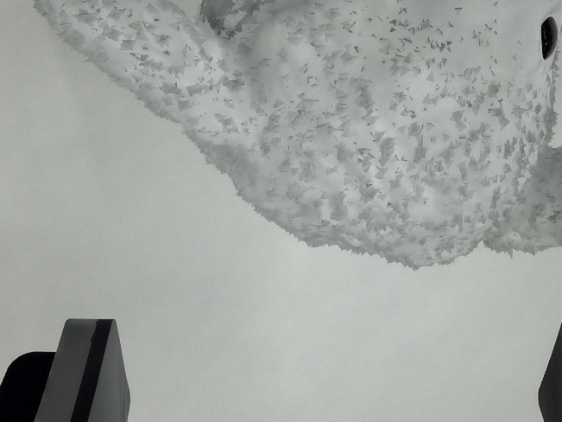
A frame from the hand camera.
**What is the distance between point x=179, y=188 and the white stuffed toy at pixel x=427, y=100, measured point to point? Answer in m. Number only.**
0.243

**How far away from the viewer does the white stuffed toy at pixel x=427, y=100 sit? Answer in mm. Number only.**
170

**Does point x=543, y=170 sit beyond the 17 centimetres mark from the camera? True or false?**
True.

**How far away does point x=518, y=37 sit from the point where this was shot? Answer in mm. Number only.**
171

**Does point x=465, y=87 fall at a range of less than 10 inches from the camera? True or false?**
True.

